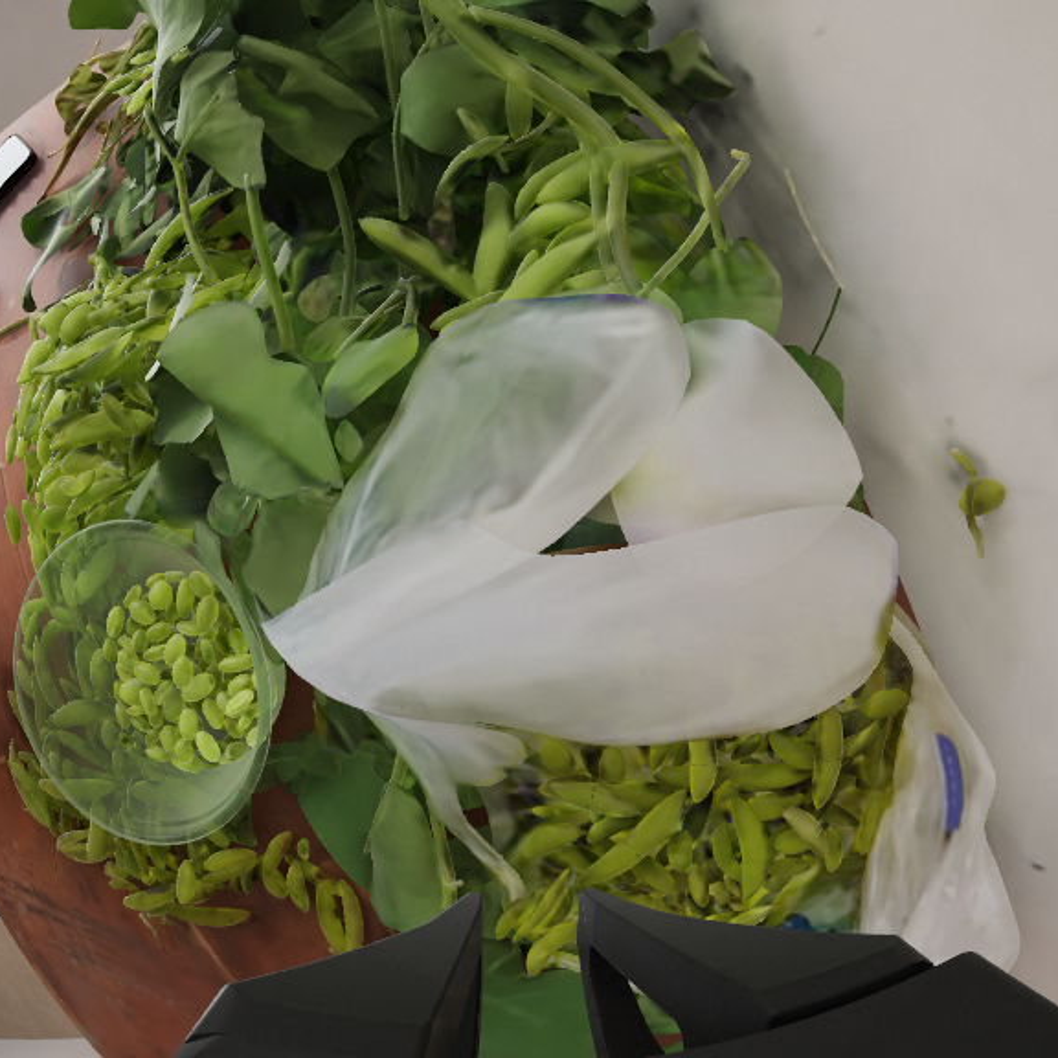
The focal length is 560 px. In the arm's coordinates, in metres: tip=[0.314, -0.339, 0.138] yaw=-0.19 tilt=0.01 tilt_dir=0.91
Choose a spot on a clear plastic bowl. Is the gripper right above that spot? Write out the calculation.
Clear plastic bowl: pixel (87, 739)
Where the gripper would land: (512, 786)
Gap right in the picture ≈ -0.172 m
Gap up in the picture ≈ 0.005 m
Picture right, in the arm's axes = (cos(yaw), sin(yaw)) = (cos(-0.19), sin(-0.19)) = (0.982, -0.189)
Picture up, in the arm's axes = (-sin(yaw), cos(yaw)) = (0.189, 0.982)
Move = gap right × picture right + gap up × picture up = -0.172 × (0.982, -0.189) + 0.005 × (0.189, 0.982) = (-0.168, 0.037) m
New position = tip + move = (0.314, -0.339) + (-0.168, 0.037) = (0.146, -0.302) m
Length of the move = √((-0.168)² + 0.037²) = 0.172 m
Lined up (within 0.02 m)? 0.172 ≥ 0.02, so no
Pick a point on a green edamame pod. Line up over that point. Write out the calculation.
Green edamame pod: pixel (667, 814)
Where the gripper would land: (512, 786)
Gap right in the picture ≈ 0.055 m
Gap up in the picture ≈ -0.012 m
Picture right, in the arm's axes = (cos(yaw), sin(yaw)) = (cos(-0.19), sin(-0.19)) = (0.982, -0.189)
Picture up, in the arm's axes = (-sin(yaw), cos(yaw)) = (0.189, 0.982)
Move = gap right × picture right + gap up × picture up = 0.055 × (0.982, -0.189) + (-0.012) × (0.189, 0.982) = (0.052, -0.022) m
New position = tip + move = (0.314, -0.339) + (0.052, -0.022) = (0.366, -0.361) m
Length of the move = √(0.052² + (-0.022)²) = 0.056 m
Already lined up (within 0.02 m)? 0.056 ≥ 0.02, so no
